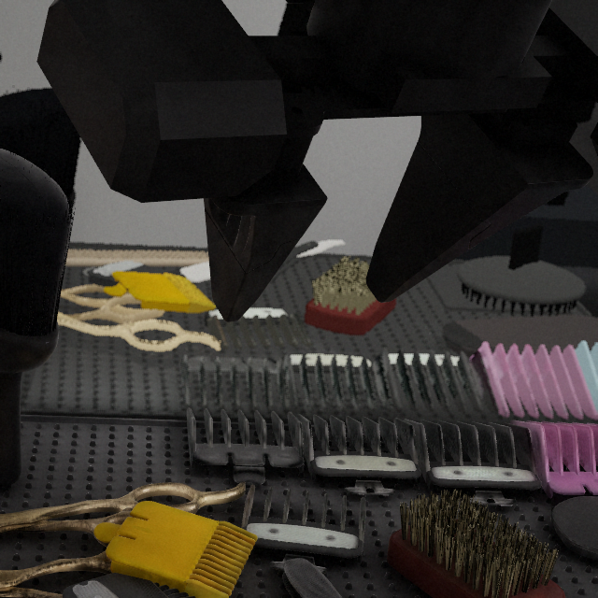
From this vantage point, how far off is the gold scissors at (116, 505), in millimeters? 535 mm.
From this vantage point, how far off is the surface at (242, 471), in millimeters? 576 mm.
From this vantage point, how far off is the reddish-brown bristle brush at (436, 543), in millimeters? 502 mm.
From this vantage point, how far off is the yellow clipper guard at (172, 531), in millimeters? 500 mm.
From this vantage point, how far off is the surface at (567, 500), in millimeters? 572 mm.
